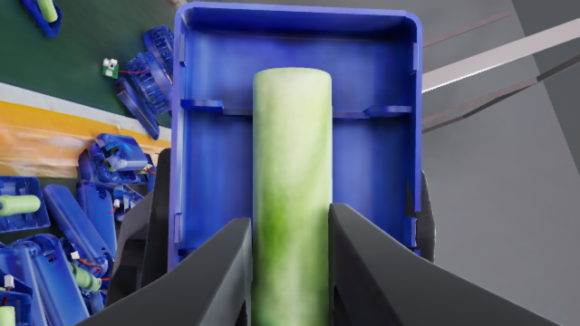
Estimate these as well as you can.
Is the blue casing located at column 54, row 201 on the gripper's right or left side?
That's left.
i need the depth for the blue casing located at column 54, row 201
A rough figure will do.
That's 50 centimeters.
